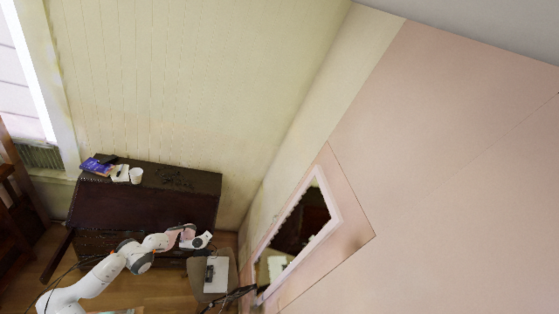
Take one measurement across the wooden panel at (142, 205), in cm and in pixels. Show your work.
Physical size ≈ 34.1 cm
Edges: (140, 231), (145, 186)
Apparent size = √((145 - 140)² + (231 - 186)²) = 45 px
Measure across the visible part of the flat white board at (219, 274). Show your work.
Physical size ≈ 20.1 cm
Edges: (205, 274), (227, 275)
Apparent size = √((227 - 205)² + (275 - 274)²) = 22 px
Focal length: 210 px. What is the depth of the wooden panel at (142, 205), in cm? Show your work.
Depth = focal length · physical size / apparent size = 210 · 34.1 / 45 = 159.1 cm
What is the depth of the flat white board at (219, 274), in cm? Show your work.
Depth = focal length · physical size / apparent size = 210 · 20.1 / 22 = 191.9 cm
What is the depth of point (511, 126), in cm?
51.4
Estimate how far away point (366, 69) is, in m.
1.053
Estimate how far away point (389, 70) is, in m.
0.911
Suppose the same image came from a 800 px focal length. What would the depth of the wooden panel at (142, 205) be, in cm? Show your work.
Depth = focal length · physical size / apparent size = 800 · 34.1 / 45 = 606.2 cm
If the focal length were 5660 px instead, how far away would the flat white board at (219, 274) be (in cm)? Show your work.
Depth = focal length · physical size / apparent size = 5660 · 20.1 / 22 = 5171.2 cm
